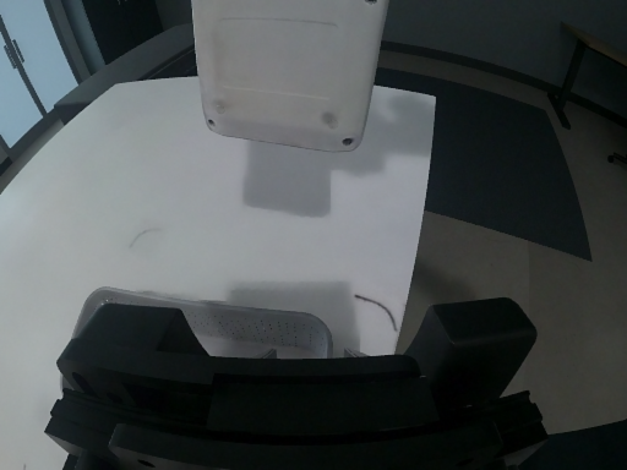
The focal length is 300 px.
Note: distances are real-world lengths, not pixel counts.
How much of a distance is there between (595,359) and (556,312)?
28.2 centimetres

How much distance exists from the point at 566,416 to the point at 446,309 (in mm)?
1243

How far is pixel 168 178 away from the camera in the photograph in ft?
1.149

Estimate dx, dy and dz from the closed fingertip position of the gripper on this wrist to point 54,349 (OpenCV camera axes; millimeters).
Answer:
(-263, 53, 62)

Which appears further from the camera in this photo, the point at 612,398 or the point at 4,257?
the point at 612,398

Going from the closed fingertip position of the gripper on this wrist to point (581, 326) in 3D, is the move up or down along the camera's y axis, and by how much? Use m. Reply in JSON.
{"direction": "down", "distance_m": 0.307}

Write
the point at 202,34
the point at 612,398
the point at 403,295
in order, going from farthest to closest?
the point at 612,398
the point at 403,295
the point at 202,34

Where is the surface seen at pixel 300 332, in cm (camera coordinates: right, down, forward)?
(-0.8, 6.3, 19.0)

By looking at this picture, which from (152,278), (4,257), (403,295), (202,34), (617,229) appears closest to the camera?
(202,34)

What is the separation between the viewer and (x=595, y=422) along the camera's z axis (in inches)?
24.39

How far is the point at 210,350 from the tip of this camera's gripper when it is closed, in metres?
0.104

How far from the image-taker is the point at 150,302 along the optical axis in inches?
7.42

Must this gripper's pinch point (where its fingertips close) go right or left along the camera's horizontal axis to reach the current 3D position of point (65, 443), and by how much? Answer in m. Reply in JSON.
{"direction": "left", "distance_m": 0.038}

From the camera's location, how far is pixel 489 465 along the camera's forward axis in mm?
29

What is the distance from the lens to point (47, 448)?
15.3cm

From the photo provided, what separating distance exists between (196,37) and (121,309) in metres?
0.126

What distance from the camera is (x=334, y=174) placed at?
1.079ft

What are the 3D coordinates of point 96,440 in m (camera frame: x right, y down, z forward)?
(-0.033, 0.031, 0.030)

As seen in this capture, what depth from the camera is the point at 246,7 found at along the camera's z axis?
0.325 ft

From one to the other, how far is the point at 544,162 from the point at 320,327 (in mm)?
1942

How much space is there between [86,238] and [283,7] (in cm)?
34.9

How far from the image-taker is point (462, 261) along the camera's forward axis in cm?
110.2

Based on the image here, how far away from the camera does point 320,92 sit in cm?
12.4

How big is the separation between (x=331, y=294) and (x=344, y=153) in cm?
18.1

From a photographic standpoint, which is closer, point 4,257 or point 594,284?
point 4,257

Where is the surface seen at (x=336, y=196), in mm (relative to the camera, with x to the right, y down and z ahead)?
(23, -39, 309)

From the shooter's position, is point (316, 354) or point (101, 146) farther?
point (101, 146)
